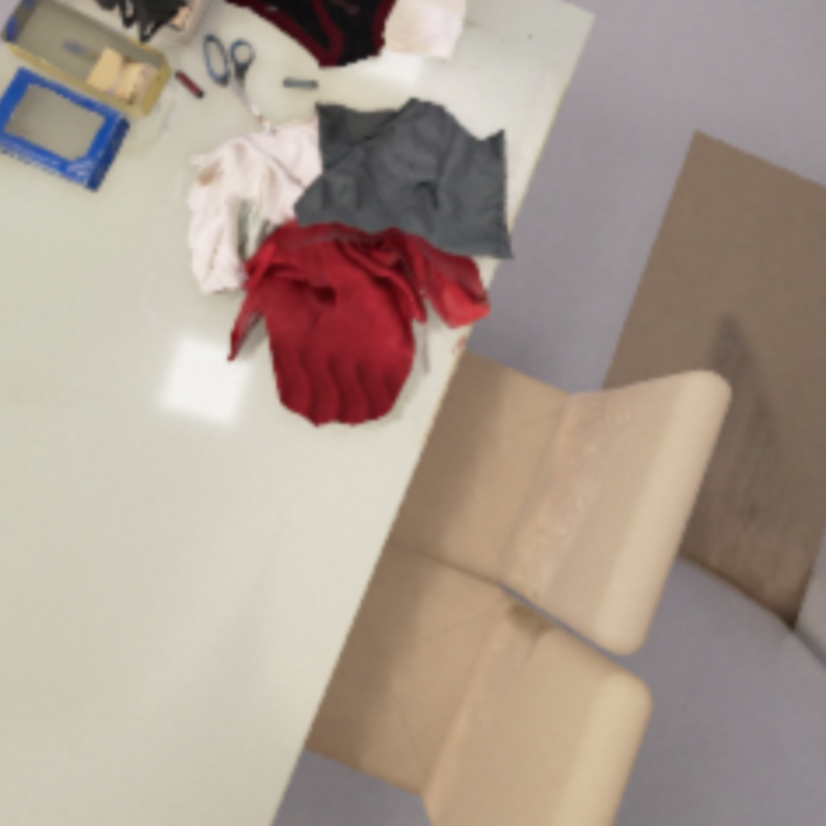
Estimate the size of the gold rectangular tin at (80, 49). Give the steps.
True size ≈ 28.0 cm
Edges: (11, 15), (162, 90)
Size in pixels = √((162 − 11)² + (90 − 15)²) = 169 px
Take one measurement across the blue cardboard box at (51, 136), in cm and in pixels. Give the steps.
True size ≈ 14.3 cm
Edges: (37, 167), (72, 91)
Size in pixels = √((72 − 37)² + (167 − 91)²) = 84 px
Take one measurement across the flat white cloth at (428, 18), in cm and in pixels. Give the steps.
True size ≈ 13.1 cm
Edges: (393, 7), (461, 28)
Size in pixels = √((461 − 393)² + (28 − 7)²) = 71 px
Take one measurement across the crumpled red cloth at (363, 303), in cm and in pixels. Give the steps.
True size ≈ 33.1 cm
Edges: (339, 422), (379, 231)
Size in pixels = √((379 − 339)² + (422 − 231)²) = 195 px
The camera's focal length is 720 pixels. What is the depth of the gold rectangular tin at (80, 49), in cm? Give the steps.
Depth = focal length × true size ÷ size in pixels = 720 × 28.0 ÷ 169 = 119.3 cm
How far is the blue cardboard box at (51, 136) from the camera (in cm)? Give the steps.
Depth = focal length × true size ÷ size in pixels = 720 × 14.3 ÷ 84 = 122.6 cm
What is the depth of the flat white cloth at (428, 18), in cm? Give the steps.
Depth = focal length × true size ÷ size in pixels = 720 × 13.1 ÷ 71 = 132.8 cm
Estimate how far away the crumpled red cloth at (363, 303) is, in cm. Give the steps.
Depth = focal length × true size ÷ size in pixels = 720 × 33.1 ÷ 195 = 122.2 cm
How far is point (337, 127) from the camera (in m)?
1.257
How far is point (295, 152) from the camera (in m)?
1.235
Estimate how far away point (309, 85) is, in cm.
126.6
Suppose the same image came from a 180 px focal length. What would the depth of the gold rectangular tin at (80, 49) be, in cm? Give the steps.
Depth = focal length × true size ÷ size in pixels = 180 × 28.0 ÷ 169 = 29.8 cm
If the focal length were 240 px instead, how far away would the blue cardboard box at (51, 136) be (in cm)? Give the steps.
Depth = focal length × true size ÷ size in pixels = 240 × 14.3 ÷ 84 = 40.9 cm
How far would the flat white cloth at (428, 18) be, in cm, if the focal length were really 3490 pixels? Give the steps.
Depth = focal length × true size ÷ size in pixels = 3490 × 13.1 ÷ 71 = 643.9 cm
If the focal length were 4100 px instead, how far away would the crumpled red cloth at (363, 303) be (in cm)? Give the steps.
Depth = focal length × true size ÷ size in pixels = 4100 × 33.1 ÷ 195 = 695.9 cm
